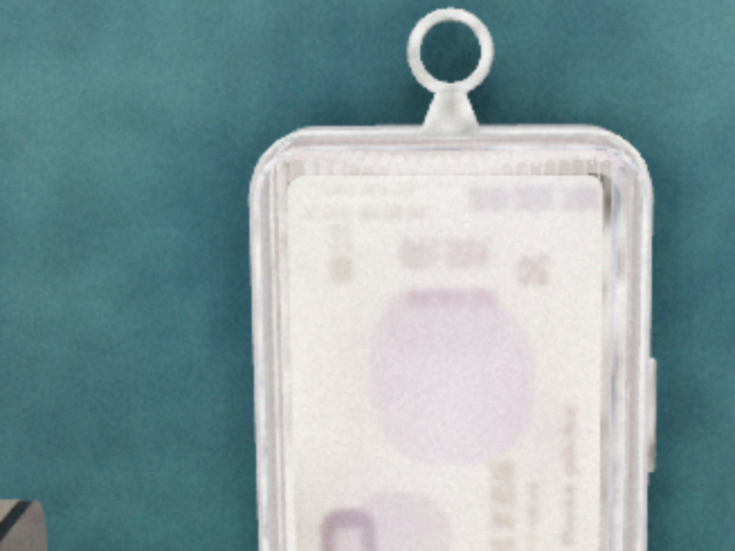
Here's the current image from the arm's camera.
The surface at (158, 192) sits 0.268 meters from the camera.
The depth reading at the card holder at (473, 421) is 0.246 meters.
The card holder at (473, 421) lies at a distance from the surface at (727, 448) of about 0.051 meters.
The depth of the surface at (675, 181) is 0.263 meters.
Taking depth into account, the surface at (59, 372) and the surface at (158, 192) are 0.034 meters apart.
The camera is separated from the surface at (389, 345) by 0.244 meters.
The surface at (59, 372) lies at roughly 0.274 meters from the camera.
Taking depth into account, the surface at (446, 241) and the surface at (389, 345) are 0.017 meters apart.
